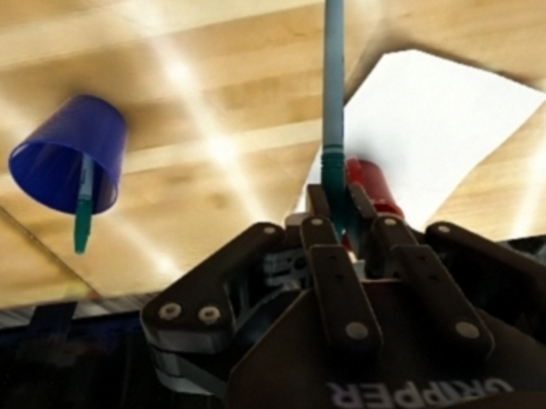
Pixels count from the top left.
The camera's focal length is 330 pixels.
left or right from the gripper to the white paper located at 395,115:
right
left or right from the gripper to the blue cup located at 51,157:
left
tool tip to the marker located at 337,64:
2.5 inches
